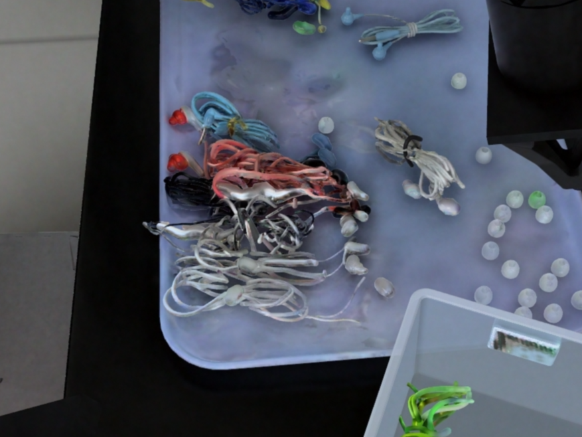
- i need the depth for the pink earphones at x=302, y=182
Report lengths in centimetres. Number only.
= 59
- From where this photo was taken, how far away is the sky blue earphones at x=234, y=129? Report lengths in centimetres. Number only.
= 63
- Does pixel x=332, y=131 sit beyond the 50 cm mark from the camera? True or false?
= True.
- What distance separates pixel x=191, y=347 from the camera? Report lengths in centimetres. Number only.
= 56
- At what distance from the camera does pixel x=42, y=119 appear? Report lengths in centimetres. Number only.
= 126
